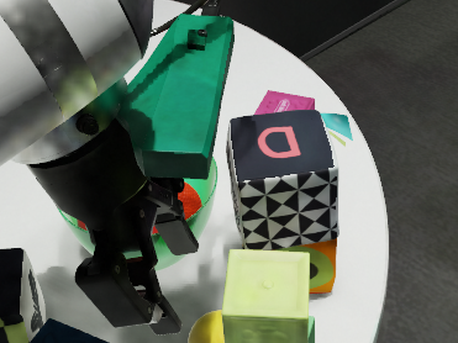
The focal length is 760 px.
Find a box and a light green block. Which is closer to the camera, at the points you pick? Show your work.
Box: at (269, 207), depth ≈ 58.2 cm
Light green block: at (268, 330), depth ≈ 47.4 cm
Depths: 47.4 < 58.2
Closer: light green block
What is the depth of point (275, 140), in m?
0.595
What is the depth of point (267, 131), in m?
0.604
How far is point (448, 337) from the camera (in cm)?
149.4
